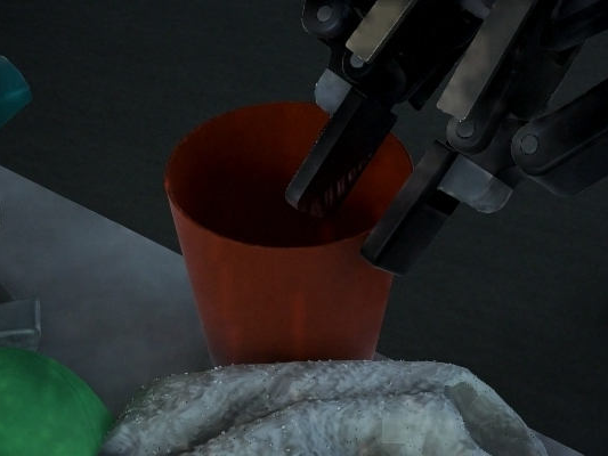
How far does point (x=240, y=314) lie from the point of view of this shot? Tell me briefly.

Point (x=240, y=314) sits about 30.5 cm away.

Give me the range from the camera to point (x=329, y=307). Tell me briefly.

It's roughly 30.0 cm from the lens.

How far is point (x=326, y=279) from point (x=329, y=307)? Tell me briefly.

Around 1.3 cm, point to point.

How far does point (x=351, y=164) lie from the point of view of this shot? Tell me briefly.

Depth: 29.8 cm.

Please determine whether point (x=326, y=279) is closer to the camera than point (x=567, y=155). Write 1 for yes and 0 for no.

0

